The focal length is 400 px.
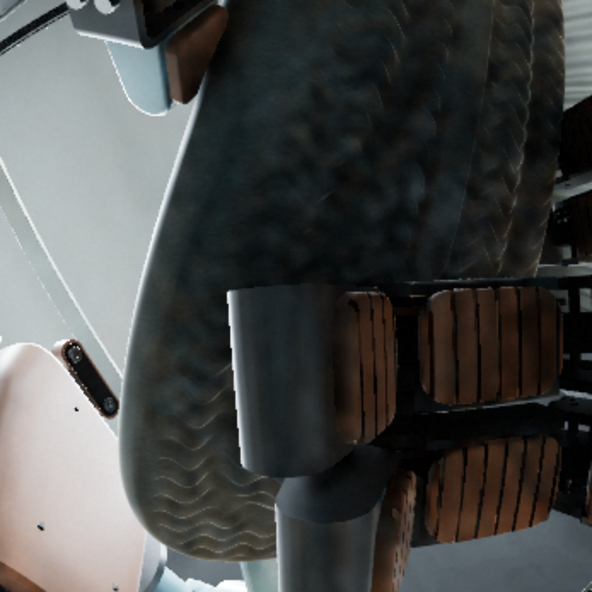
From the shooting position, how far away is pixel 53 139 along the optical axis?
1.530m

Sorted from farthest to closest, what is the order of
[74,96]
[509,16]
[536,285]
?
[74,96]
[509,16]
[536,285]

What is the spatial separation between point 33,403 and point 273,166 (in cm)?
36.4

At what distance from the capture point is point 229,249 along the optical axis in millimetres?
74

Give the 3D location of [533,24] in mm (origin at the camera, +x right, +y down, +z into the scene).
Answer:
(71, -82, 85)

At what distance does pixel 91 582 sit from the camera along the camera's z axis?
0.772 feet

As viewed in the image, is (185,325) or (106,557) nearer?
(185,325)

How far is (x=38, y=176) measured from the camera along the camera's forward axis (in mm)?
1553

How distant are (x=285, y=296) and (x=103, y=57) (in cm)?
205.6

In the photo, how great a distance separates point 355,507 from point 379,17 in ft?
0.292

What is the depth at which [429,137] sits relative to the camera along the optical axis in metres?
0.082

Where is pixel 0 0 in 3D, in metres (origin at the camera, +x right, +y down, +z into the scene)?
(-1.016, -1.110, 0.864)

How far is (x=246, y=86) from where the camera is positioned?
0.228ft

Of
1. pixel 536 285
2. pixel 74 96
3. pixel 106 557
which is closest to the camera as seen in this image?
pixel 536 285

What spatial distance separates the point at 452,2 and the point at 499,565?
1.696 metres

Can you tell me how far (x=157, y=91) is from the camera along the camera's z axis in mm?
73

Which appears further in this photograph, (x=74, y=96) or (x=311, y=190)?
(x=74, y=96)

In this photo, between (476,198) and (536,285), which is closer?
(536,285)

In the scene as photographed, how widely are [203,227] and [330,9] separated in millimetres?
53

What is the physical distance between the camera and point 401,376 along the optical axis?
6.1 centimetres

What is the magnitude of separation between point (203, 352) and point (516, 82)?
106mm

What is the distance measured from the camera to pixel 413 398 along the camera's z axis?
5.9 centimetres

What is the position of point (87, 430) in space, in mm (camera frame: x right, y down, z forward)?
(-234, 149, 385)
